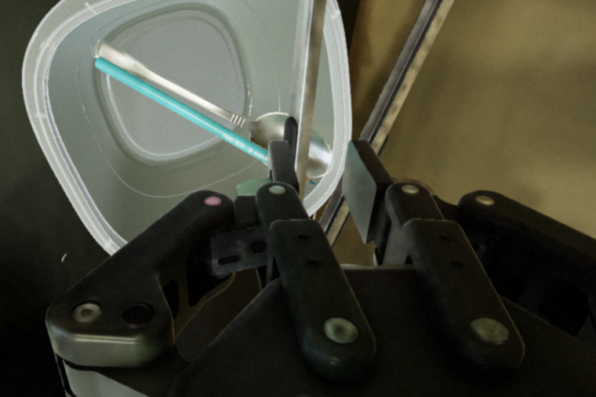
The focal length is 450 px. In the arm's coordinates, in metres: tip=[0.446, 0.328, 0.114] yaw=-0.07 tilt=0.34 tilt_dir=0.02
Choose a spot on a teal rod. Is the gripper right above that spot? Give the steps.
Teal rod: pixel (214, 128)
Going straight down, the gripper lands at: (198, 74)
Error right in the image ≈ -0.005 m (measured in the arm's xy plane; from this camera angle, the point appears right of the landing spot)
Error up in the image ≈ -0.020 m
Image right, in the arm's axes = (cos(yaw), sin(yaw)) = (cos(-0.07), sin(-0.07)) = (0.998, -0.070)
Image up, in the arm's axes = (-sin(yaw), cos(yaw)) = (0.070, 0.998)
Move = error right * image right + error up * image up = -0.005 * (0.998, -0.070) + (-0.020) * (0.070, 0.998) = (-0.006, -0.020) m
Target = tip + move = (0.446, 0.328) + (-0.006, -0.020) = (0.440, 0.308) m
Length of the move = sqrt((-0.006)^2 + (-0.020)^2) = 0.021 m
Lined up (within 0.02 m)? 0.021 >= 0.02, so no
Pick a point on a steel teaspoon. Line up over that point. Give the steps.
Steel teaspoon: pixel (267, 130)
Going straight down, the gripper lands at: (198, 74)
Error right in the image ≈ 0.029 m
Error up in the image ≈ -0.025 m
Image right, in the arm's axes = (cos(yaw), sin(yaw)) = (cos(-0.07), sin(-0.07)) = (0.998, -0.070)
Image up, in the arm's axes = (-sin(yaw), cos(yaw)) = (0.070, 0.998)
Move = error right * image right + error up * image up = 0.029 * (0.998, -0.070) + (-0.025) * (0.070, 0.998) = (0.027, -0.027) m
Target = tip + move = (0.446, 0.328) + (0.027, -0.027) = (0.473, 0.301) m
Length of the move = sqrt(0.027^2 + (-0.027)^2) = 0.038 m
Lined up before moving (within 0.02 m)? 0.038 >= 0.02, so no
